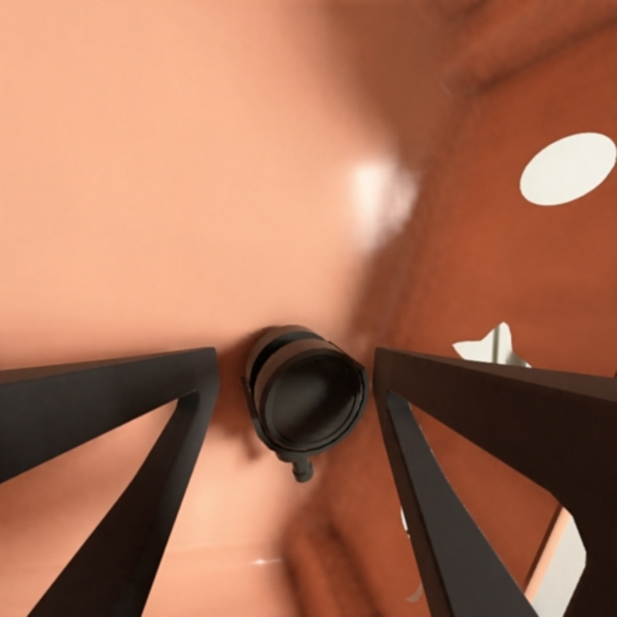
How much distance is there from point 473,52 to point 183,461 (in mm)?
171

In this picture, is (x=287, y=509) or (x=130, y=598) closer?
(x=130, y=598)

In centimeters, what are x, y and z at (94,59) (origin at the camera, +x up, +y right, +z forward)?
(6.9, -5.9, 7.5)

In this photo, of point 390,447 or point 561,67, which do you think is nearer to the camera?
point 390,447

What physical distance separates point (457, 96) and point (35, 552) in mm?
238

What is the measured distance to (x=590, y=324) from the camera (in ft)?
0.254

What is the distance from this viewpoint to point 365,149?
0.107 m

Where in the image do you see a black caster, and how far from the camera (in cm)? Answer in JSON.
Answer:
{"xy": [299, 371], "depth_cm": 7.8}

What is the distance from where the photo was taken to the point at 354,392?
8.7cm

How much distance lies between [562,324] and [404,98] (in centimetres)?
10.0

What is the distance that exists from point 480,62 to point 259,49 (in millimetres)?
88

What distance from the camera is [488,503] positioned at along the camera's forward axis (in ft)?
0.291

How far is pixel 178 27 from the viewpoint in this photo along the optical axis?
0.262ft

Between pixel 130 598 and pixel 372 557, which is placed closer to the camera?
pixel 130 598

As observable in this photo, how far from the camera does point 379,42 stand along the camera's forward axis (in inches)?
3.97

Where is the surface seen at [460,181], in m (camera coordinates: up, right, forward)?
(0.054, 0.065, 0.116)

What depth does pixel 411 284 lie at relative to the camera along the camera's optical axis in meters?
0.124

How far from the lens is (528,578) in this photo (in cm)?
8.0
